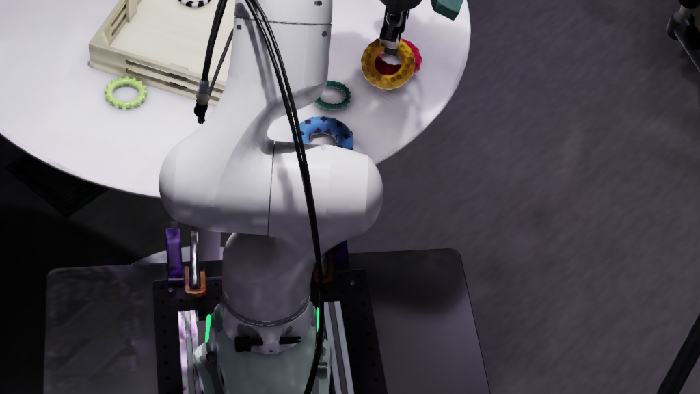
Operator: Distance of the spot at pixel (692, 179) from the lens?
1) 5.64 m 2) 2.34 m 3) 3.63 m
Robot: 3
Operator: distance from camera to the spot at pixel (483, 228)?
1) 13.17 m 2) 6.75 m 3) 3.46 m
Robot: 3
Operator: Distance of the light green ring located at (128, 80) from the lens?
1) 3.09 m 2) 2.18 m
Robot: 2
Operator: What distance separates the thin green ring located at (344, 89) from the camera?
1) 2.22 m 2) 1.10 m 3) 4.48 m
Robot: 1
